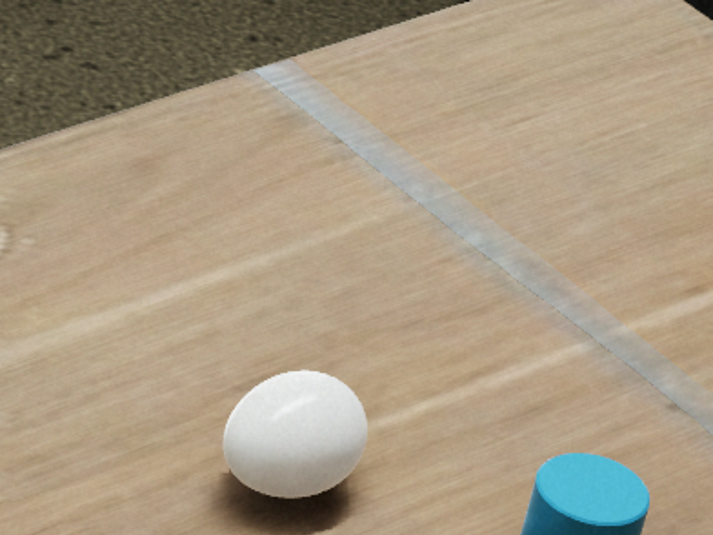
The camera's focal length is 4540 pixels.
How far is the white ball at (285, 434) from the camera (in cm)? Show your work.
Real span ≈ 5.4 cm
Edges: (224, 434), (366, 434)
Apparent span = 366 - 224 = 142 px
Distance from the camera = focal length × real span / apparent span = 4540 × 5.4 / 142 = 172.6 cm
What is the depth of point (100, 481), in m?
1.698
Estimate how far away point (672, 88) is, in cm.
199.5
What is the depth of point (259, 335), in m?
1.791
